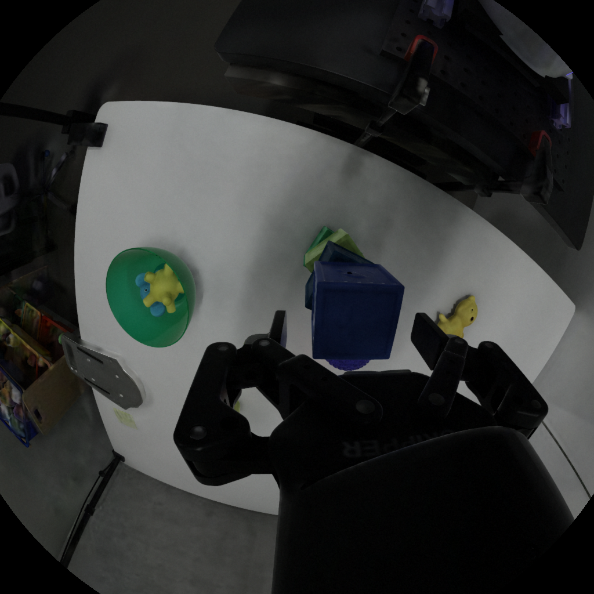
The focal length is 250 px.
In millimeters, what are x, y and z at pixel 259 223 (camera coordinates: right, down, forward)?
(-53, -105, 335)

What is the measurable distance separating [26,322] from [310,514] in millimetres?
1702

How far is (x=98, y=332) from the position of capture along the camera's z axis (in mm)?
425

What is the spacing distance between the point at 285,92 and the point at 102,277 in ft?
1.461

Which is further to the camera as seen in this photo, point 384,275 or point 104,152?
point 104,152

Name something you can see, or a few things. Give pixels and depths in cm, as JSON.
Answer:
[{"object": "yellow spiky toy", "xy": [166, 289], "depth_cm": 30.1}, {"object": "yellow animal toy", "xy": [464, 308], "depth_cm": 34.3}, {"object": "dark blue block", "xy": [332, 251], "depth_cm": 19.0}]

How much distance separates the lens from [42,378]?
0.541 meters

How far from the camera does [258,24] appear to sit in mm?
140

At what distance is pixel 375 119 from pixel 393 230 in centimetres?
16.3

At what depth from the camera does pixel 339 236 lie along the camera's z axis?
250 millimetres

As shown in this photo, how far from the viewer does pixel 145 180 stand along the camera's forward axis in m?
0.309

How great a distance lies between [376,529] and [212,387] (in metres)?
0.070

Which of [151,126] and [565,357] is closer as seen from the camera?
[151,126]

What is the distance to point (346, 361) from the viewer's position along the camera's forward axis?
1.041 ft

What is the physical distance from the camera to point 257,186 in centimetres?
31.5

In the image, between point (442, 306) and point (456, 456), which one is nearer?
point (456, 456)

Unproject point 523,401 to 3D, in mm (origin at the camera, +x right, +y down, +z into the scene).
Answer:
(90, 41, 61)

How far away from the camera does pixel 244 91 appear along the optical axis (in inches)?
9.21
